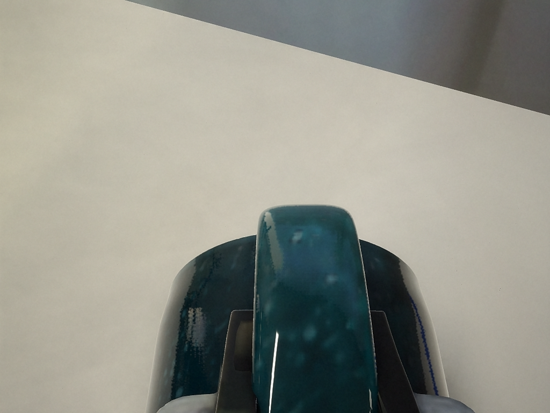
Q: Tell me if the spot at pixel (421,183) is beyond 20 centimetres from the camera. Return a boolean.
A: true
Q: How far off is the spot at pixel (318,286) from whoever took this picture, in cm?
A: Along the camera's viewing axis, the spot at pixel (318,286) is 10.9 centimetres out.
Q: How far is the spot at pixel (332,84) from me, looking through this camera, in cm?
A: The camera sees the spot at pixel (332,84) at a depth of 36.2 centimetres.
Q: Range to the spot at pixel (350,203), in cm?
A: From the viewpoint of this photo, the spot at pixel (350,203) is 30.0 centimetres away.
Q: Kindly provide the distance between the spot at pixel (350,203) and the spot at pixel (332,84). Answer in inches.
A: Measured point to point, the spot at pixel (350,203) and the spot at pixel (332,84) are 4.0 inches apart.
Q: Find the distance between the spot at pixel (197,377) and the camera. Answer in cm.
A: The spot at pixel (197,377) has a depth from the camera of 14.2 centimetres.
